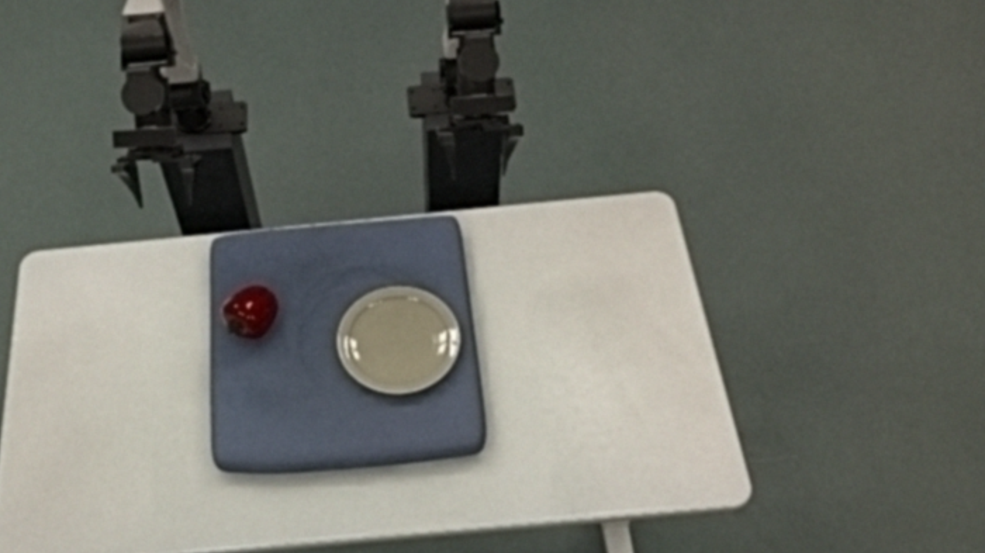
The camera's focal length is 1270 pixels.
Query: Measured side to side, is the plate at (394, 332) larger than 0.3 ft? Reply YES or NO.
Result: YES
